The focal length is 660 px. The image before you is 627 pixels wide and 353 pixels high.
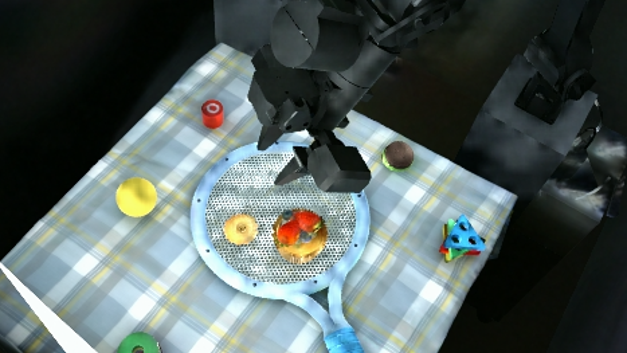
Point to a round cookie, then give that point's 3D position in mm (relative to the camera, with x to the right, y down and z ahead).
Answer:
[236,228], at (-96, 66, 831)

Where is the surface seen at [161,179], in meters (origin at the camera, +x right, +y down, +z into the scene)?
(-0.201, 0.004, 0.878)

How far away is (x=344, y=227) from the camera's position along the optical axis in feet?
2.800

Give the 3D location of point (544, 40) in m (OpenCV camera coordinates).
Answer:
(0.307, -0.180, 0.879)

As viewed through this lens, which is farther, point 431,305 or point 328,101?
point 431,305

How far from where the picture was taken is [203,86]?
96.3 centimetres

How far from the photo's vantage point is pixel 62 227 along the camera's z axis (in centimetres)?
82.9

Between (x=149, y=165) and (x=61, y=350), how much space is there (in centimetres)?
26.0

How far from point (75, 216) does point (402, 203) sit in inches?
16.64

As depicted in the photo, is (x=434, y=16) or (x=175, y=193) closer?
(x=434, y=16)

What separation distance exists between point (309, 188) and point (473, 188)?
229 millimetres

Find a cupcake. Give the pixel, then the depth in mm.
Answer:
[298, 224], 780 mm

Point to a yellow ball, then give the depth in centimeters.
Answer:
(140, 195), 81.2 centimeters

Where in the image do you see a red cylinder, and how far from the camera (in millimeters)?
(212, 118), 905 millimeters

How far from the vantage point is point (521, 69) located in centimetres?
104.1

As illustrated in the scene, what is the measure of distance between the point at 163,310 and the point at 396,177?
355 mm

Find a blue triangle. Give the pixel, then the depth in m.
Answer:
(465, 236), 0.837 m

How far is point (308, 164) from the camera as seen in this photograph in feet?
2.135

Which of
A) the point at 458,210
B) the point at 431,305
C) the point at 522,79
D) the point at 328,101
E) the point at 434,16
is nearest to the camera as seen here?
the point at 434,16

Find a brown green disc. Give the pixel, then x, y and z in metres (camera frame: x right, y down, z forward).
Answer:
(400, 153), at (0.121, -0.032, 0.918)

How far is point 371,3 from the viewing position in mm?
590

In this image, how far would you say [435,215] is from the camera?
0.888m

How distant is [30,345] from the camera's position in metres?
0.752
